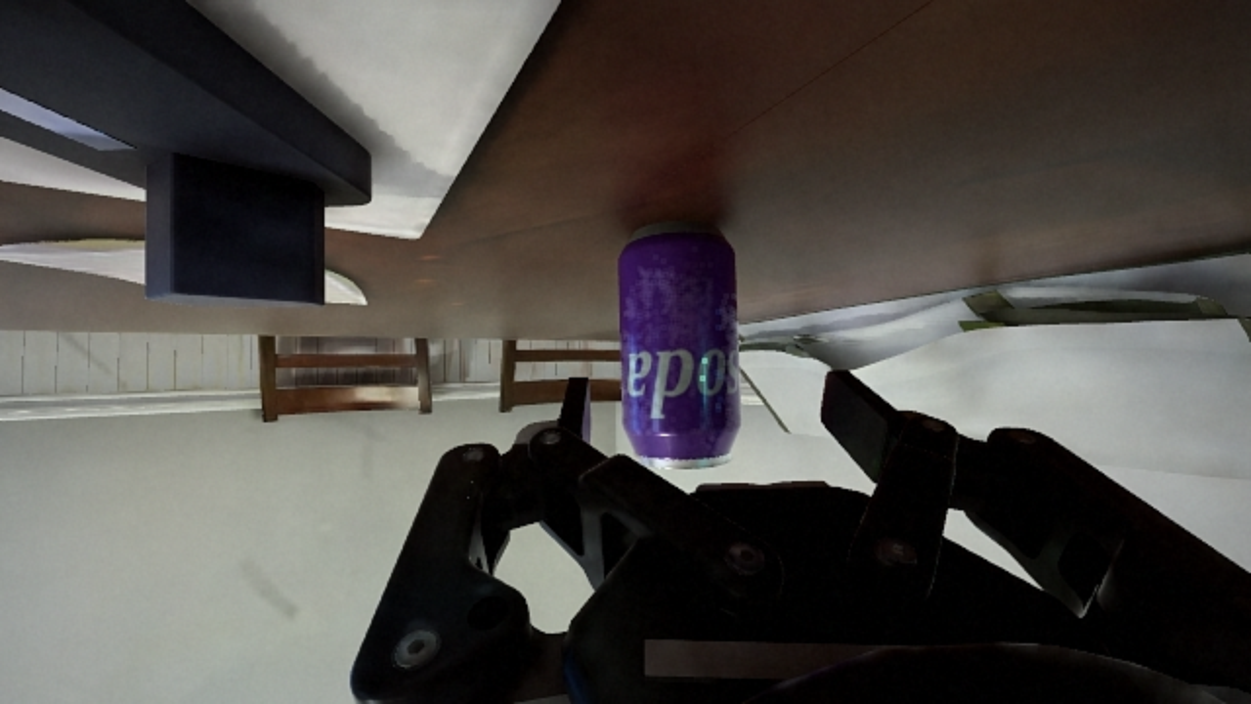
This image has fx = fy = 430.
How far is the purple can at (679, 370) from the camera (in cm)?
21.6
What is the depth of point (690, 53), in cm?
10.5
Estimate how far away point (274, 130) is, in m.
0.097
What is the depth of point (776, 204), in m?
0.203
